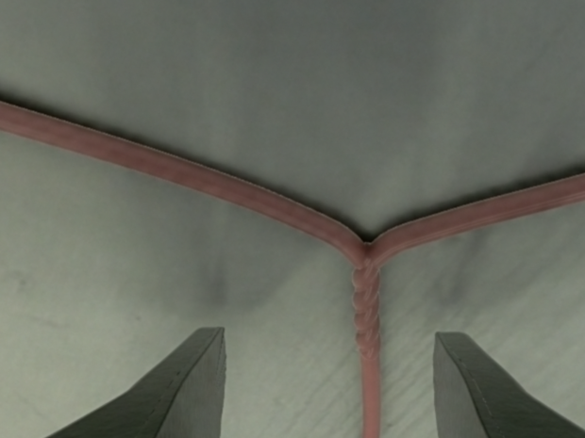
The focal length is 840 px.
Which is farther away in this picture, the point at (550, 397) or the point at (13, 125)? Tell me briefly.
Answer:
The point at (550, 397) is more distant.
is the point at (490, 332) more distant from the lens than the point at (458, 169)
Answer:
Yes
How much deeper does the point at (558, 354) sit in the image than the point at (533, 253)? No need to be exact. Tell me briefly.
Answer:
It's 0.02 m deeper.
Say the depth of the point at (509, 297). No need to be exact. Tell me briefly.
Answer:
About 0.15 m from the camera.
